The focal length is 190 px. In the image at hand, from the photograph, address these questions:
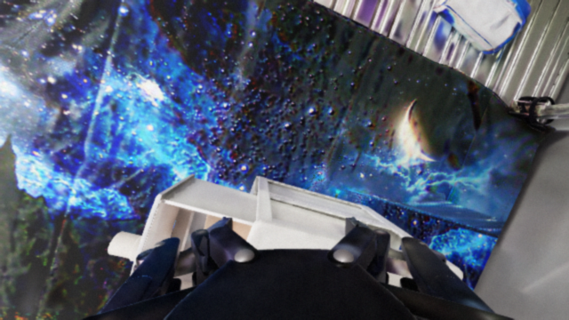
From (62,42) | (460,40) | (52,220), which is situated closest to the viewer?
(62,42)

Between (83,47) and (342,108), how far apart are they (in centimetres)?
44.2

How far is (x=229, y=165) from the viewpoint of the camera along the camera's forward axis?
0.363m

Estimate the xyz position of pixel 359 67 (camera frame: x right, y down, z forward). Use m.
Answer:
(0.142, -0.175, 0.368)

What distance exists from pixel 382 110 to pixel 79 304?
2.241 feet

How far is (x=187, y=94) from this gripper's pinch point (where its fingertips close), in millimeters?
297

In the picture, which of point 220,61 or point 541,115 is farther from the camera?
point 541,115

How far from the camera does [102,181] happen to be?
0.341 m

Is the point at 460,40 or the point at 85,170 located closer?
the point at 85,170

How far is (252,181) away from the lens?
0.372 meters

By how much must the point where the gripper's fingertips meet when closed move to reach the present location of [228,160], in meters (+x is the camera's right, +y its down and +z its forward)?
(-0.108, -0.050, 0.200)

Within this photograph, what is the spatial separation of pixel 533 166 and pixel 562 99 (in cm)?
16.2

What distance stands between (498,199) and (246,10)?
26.03 inches

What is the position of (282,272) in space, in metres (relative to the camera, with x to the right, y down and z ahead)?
(-0.001, 0.032, 0.056)

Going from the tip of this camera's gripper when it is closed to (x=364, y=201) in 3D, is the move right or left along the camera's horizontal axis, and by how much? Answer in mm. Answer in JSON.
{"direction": "right", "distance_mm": 162}

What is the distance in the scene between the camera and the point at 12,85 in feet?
1.005

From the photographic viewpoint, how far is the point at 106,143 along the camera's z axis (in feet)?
1.093

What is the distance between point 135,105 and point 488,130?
69.7 cm

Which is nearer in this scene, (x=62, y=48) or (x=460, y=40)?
(x=62, y=48)

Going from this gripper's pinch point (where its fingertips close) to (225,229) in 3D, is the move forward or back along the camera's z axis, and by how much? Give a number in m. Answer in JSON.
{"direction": "back", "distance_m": 0.077}

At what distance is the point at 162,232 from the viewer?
212mm

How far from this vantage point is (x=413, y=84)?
0.385 m

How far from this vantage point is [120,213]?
1.151 feet

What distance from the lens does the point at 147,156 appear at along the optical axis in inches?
13.53

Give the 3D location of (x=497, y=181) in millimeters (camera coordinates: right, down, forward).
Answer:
(478, 49, 438)

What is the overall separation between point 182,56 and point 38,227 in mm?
387

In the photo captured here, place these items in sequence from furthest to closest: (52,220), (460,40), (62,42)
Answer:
(460,40)
(52,220)
(62,42)
